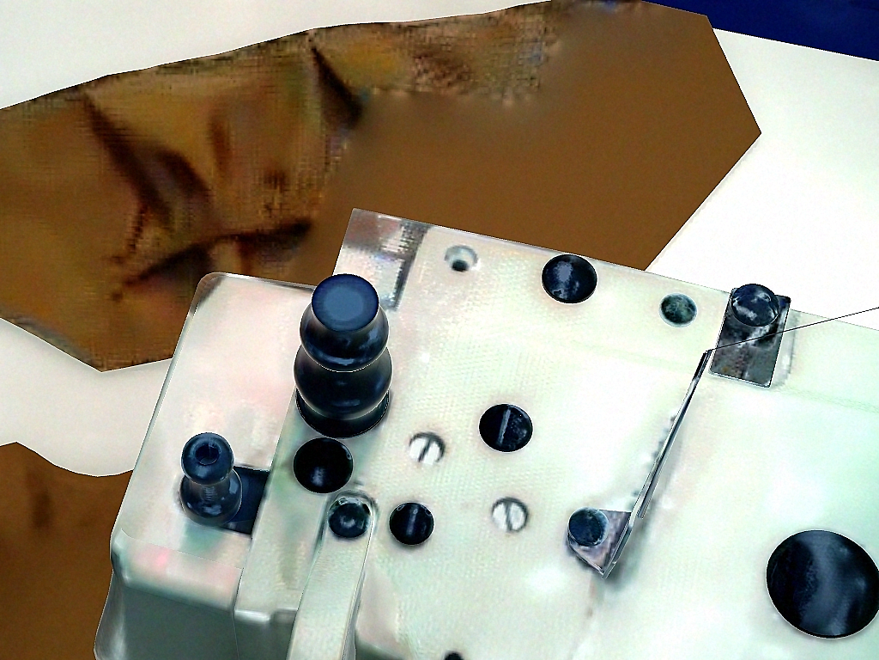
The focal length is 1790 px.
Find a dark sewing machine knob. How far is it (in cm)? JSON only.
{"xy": [351, 354], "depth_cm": 34.3}
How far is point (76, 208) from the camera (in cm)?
63.9
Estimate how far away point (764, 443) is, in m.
0.375
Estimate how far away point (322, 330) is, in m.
0.340
